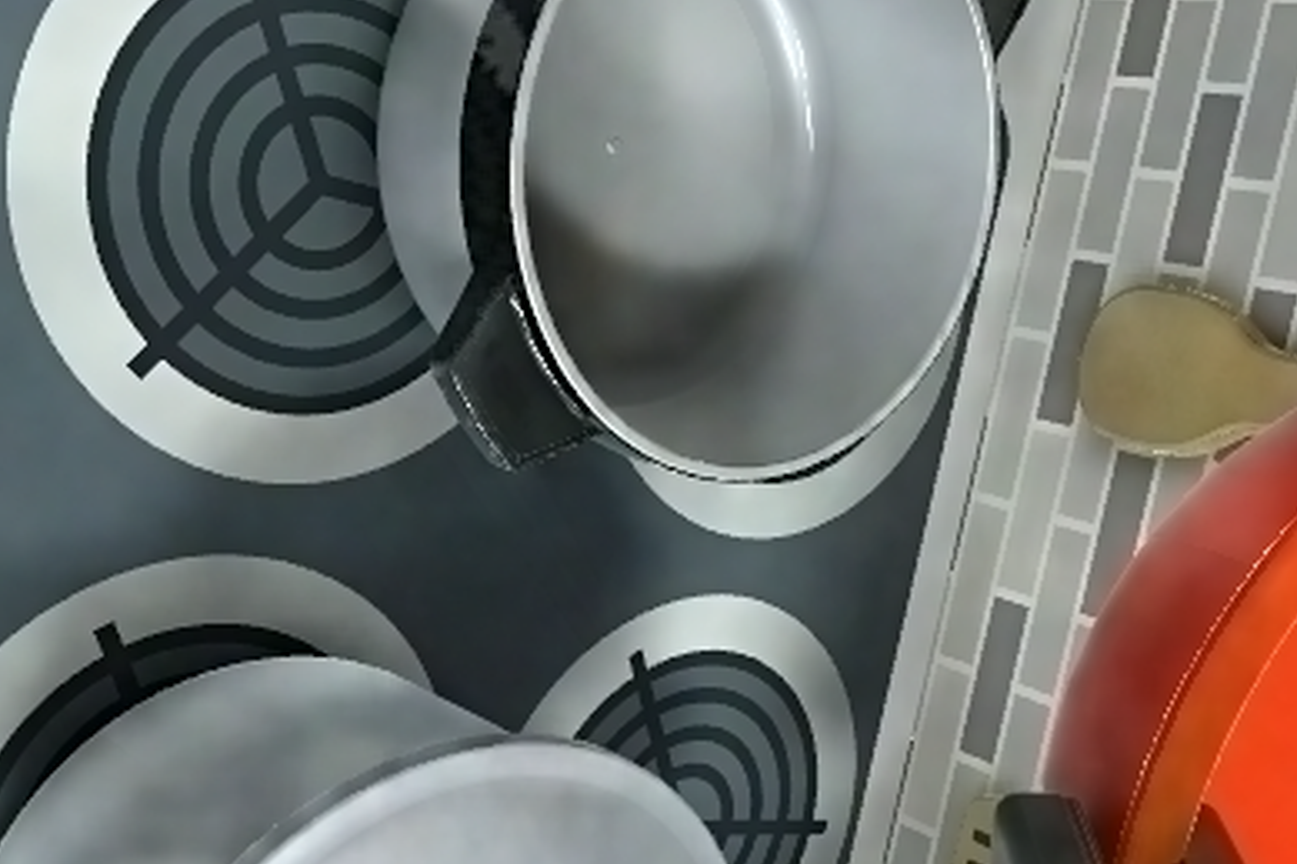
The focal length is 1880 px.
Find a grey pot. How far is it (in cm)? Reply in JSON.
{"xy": [648, 261], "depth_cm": 41.3}
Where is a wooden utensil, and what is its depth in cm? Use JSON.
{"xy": [1195, 388], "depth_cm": 44.5}
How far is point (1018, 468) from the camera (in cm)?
49.5
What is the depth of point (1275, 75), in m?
0.449
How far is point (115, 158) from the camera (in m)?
0.335
